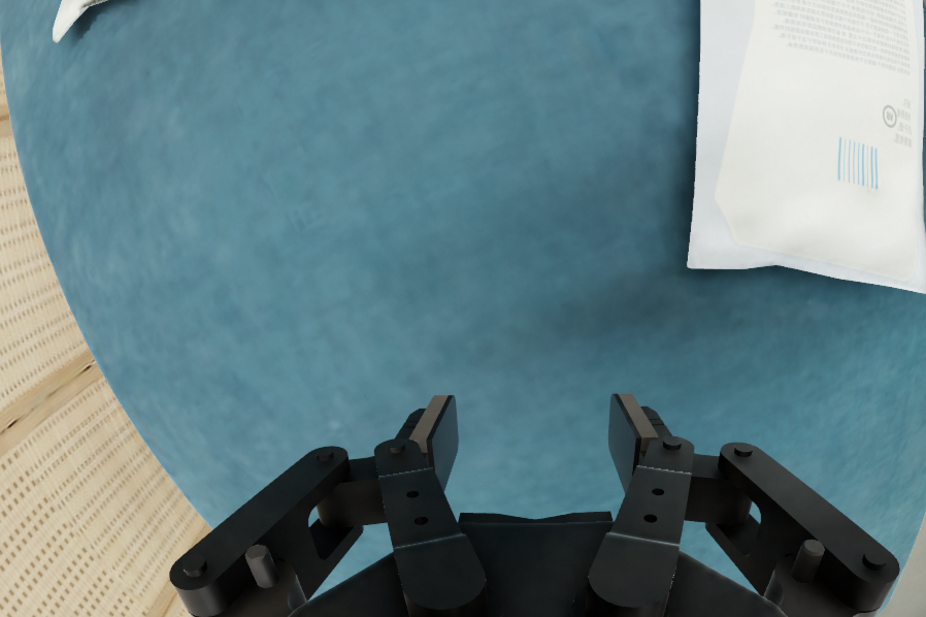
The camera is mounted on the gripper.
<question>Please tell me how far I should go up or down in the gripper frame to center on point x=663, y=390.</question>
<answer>28 mm down</answer>
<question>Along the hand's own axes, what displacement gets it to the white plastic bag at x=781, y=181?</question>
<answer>123 mm right, 97 mm up, 61 mm forward</answer>
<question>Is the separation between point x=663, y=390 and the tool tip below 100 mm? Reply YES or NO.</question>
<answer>NO</answer>
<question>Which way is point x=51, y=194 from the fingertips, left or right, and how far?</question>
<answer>398 mm left</answer>
